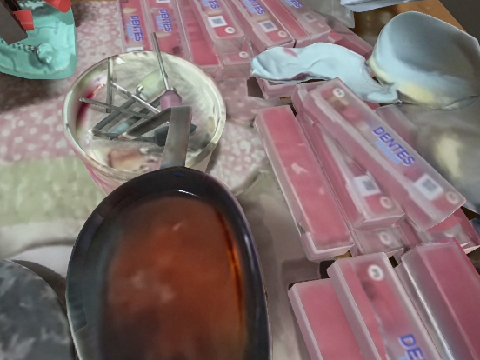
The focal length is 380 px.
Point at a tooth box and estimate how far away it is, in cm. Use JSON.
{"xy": [420, 203], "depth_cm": 17.5}
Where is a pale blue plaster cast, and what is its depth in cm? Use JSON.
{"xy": [446, 55], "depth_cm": 22.0}
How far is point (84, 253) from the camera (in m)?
0.102
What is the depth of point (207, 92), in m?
0.207
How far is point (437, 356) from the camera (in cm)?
14.9
